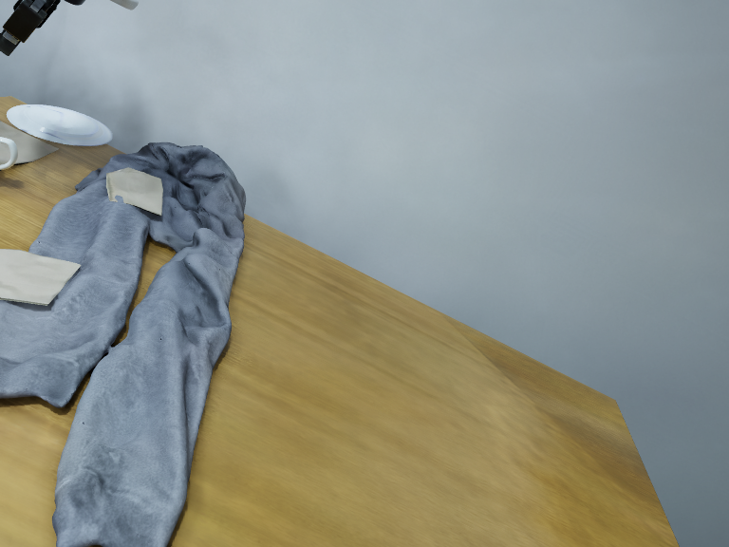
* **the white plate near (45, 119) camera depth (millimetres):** 922
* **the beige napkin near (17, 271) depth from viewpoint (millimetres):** 573
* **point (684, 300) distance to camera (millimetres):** 1032
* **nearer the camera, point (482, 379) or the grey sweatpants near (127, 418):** grey sweatpants near (127, 418)
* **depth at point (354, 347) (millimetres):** 761
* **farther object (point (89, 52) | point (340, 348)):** point (89, 52)
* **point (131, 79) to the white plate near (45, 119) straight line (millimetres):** 210
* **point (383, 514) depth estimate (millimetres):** 530
